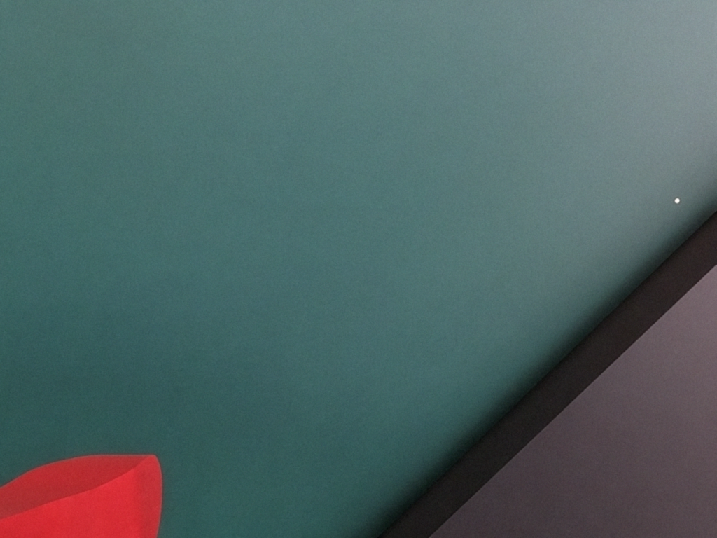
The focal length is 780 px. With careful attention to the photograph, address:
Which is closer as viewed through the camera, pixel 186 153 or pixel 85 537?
pixel 85 537

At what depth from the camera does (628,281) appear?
13.6 cm

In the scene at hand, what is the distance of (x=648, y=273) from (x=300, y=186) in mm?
62

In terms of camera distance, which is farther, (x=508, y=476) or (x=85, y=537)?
(x=508, y=476)

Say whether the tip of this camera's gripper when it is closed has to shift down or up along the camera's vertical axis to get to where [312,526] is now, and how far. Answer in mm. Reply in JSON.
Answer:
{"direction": "down", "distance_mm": 26}

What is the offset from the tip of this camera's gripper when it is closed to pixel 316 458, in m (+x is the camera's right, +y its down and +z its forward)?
(-0.002, 0.013, 0.065)

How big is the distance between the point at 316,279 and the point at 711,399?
0.221 feet

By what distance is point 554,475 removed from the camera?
5.00 inches

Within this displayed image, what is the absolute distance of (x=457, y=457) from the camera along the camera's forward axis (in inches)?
5.62

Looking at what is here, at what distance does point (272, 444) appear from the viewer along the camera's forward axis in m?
0.143

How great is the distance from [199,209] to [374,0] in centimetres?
4.5

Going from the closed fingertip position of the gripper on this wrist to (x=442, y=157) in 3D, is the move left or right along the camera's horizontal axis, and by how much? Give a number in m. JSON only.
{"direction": "right", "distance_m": 0.020}

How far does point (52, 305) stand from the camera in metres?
0.138

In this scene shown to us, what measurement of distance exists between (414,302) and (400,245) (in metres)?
0.010

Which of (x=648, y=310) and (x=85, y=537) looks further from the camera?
(x=648, y=310)

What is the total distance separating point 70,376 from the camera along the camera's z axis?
140 mm

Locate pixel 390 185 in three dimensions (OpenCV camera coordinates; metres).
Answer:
(0.005, -0.014, 0.133)

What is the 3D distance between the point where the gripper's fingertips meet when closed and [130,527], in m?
0.017

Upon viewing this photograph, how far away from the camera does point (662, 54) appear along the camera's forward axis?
0.420ft

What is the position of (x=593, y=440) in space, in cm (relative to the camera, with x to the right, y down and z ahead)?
(3.8, 2.8, 12.6)

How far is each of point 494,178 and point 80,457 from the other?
84mm

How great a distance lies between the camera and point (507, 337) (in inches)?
5.43

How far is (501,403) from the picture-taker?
0.140m

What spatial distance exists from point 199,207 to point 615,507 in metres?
0.085

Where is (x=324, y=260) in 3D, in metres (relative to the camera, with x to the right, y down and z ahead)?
(-0.006, -0.002, 0.136)
